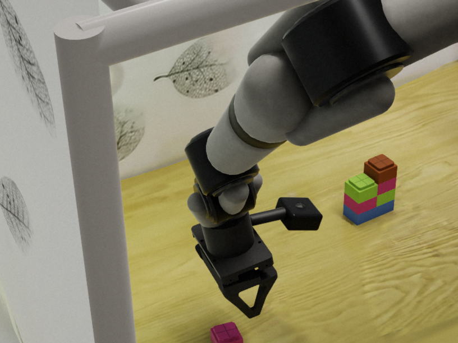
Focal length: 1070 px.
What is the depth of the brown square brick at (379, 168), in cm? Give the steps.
Real size: about 3.8 cm
Edge pixels: (375, 156), (385, 181)
Apparent size = sqrt((385 - 375)^2 + (181 - 156)^2) = 27 px
Distance = focal length * real size / apparent size = 1070 * 3.8 / 27 = 150.6 cm
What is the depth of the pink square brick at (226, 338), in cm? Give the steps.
Real size: about 3.8 cm
Edge pixels: (212, 342), (241, 335)
Apparent size = sqrt((241 - 212)^2 + (342 - 335)^2) = 30 px
Distance = focal length * real size / apparent size = 1070 * 3.8 / 30 = 135.5 cm
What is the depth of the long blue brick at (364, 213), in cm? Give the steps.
Real size: about 6.5 cm
Edge pixels: (344, 215), (390, 211)
Apparent size = sqrt((390 - 344)^2 + (215 - 211)^2) = 46 px
Distance = focal length * real size / apparent size = 1070 * 6.5 / 46 = 151.2 cm
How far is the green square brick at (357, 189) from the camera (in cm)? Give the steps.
Real size: about 4.3 cm
Edge pixels: (346, 194), (374, 182)
Apparent size = sqrt((374 - 346)^2 + (194 - 182)^2) = 30 px
Distance = focal length * real size / apparent size = 1070 * 4.3 / 30 = 153.4 cm
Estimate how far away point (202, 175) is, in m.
1.100
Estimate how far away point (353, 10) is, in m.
0.816
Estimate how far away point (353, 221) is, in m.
1.495
